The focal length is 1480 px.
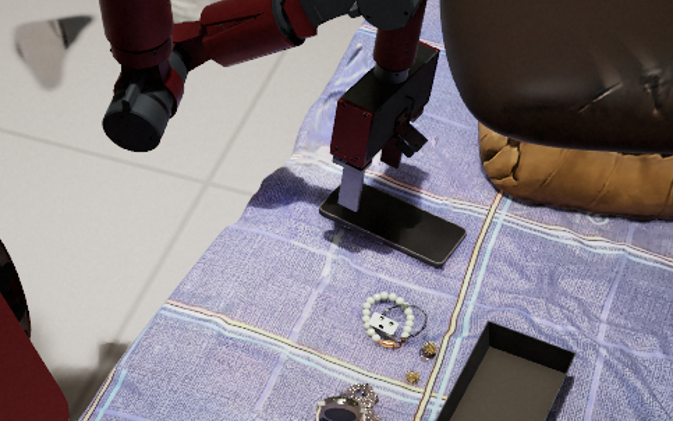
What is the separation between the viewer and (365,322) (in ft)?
5.322

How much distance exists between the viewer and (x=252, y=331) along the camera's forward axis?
1591 millimetres

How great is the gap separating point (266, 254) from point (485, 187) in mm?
308

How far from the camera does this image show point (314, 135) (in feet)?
6.126

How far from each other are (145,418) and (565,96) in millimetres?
616

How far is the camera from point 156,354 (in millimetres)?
1549

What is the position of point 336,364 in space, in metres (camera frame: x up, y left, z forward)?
(-0.164, 0.000, 1.581)

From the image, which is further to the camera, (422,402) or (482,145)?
(482,145)

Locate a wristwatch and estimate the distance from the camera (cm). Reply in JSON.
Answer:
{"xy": [354, 410], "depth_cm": 149.0}

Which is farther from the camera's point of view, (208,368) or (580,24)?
(580,24)

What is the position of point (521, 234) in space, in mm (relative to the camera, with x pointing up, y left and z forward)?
(-29, -220, 1767)

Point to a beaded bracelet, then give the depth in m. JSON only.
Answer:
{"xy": [374, 336], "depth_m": 1.607}

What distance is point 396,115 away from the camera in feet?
5.359

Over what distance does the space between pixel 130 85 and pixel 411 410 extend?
0.452m

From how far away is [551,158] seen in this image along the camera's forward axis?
179.0 centimetres

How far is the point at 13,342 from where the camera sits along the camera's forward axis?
1671 millimetres

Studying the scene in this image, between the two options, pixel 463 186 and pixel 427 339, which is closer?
pixel 427 339

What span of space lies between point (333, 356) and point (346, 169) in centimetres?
21.3

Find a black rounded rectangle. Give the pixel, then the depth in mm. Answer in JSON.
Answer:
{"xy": [401, 219], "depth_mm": 1748}

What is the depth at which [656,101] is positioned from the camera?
1.730m
